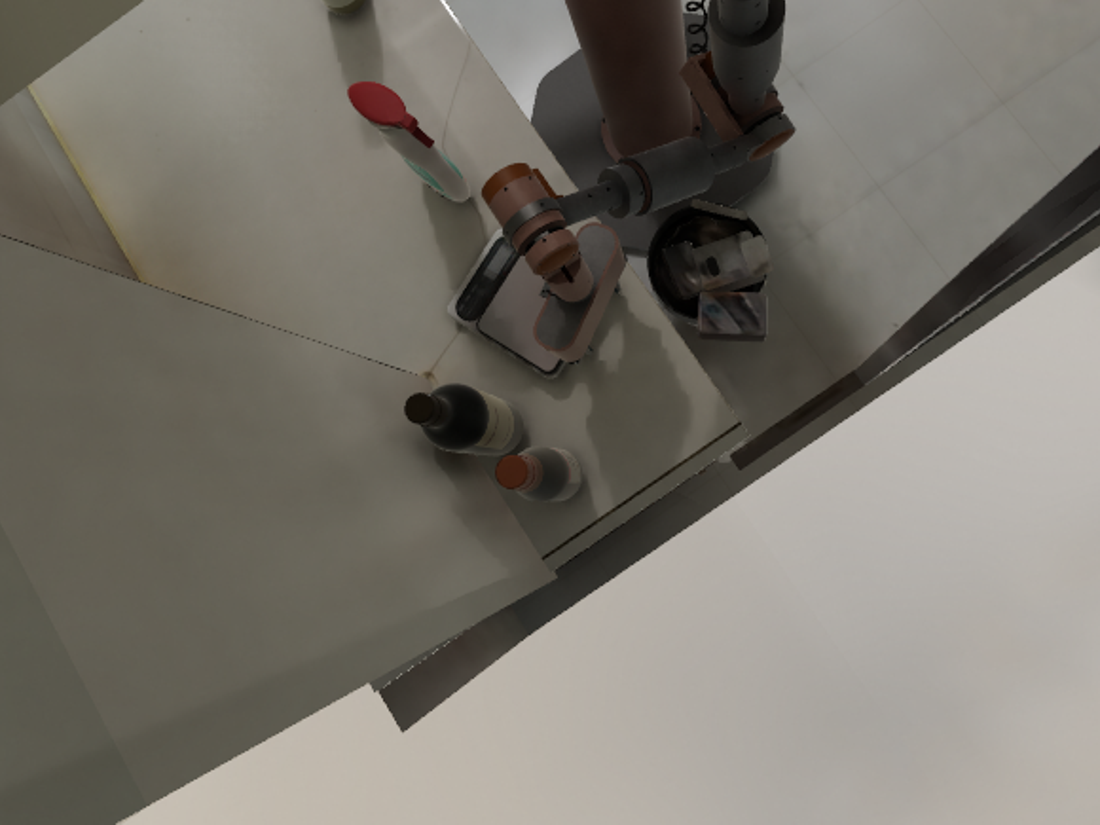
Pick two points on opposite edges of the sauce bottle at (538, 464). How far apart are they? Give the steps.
Real span ≈ 5.9 cm
Edges: (538, 445), (538, 500)
Apparent span = 500 − 445 = 55 px
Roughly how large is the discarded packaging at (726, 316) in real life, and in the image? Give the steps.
Real span ≈ 12.3 cm
Edges: (697, 316), (768, 316)
Apparent span = 768 − 697 = 71 px
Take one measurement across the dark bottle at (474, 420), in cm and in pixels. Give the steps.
Real span ≈ 6.7 cm
Edges: (467, 453), (481, 391)
Apparent span = √((481 − 467)² + (453 − 391)²) = 64 px
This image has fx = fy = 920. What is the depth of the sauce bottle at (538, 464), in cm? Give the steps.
Distance from the camera = focal length × real span / apparent span = 920 × 5.9 / 55 = 98.7 cm
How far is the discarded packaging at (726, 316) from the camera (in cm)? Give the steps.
Distance from the camera = focal length × real span / apparent span = 920 × 12.3 / 71 = 159.4 cm
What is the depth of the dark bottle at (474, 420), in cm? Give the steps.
Distance from the camera = focal length × real span / apparent span = 920 × 6.7 / 64 = 96.3 cm
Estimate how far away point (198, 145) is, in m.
1.26
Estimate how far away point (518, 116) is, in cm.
120.3
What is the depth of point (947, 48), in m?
1.90
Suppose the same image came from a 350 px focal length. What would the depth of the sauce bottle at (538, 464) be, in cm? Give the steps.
Distance from the camera = focal length × real span / apparent span = 350 × 5.9 / 55 = 37.5 cm
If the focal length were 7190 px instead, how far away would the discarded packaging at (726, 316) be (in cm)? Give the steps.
Distance from the camera = focal length × real span / apparent span = 7190 × 12.3 / 71 = 1245.6 cm
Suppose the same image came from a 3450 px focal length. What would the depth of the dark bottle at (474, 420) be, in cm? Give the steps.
Distance from the camera = focal length × real span / apparent span = 3450 × 6.7 / 64 = 361.2 cm
